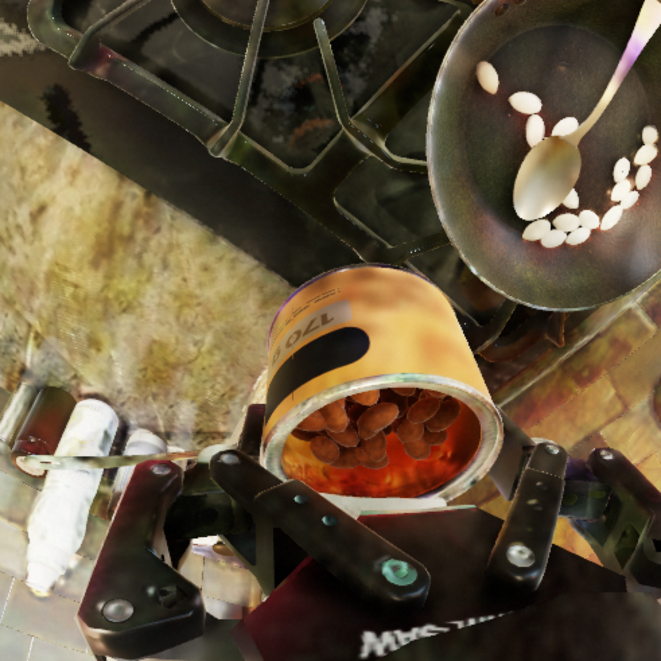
The spoon at column 547, row 158 lies at a distance from the black frying pan at column 539, row 50 of about 64 mm.
The actual distance between pixel column 205, row 579 and the white bottle at column 76, row 497 is close to 189 mm.
Given the spoon at column 547, row 158 and the black frying pan at column 539, row 50, the farther one from the lens is the spoon.
Going straight from the grate at column 364, row 132 to pixel column 14, row 142 covers 254 mm.
When the grate at column 364, row 132 and the white bottle at column 76, row 497 are compared by distance to the camera, the closer is the grate.
Measured from the camera, pixel column 617, row 273 is 249 mm away.
The distance between the lens and pixel column 205, row 579 is 421 mm.
The distance separating pixel column 523, row 159 and pixel column 617, row 273 is roughly 100 mm.
